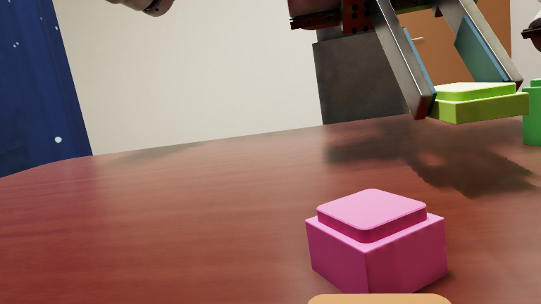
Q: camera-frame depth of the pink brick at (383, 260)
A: 3.8in
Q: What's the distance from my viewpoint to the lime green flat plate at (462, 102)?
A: 6.1in
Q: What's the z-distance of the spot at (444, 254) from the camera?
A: 4.3in
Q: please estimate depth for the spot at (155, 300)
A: 4.8in
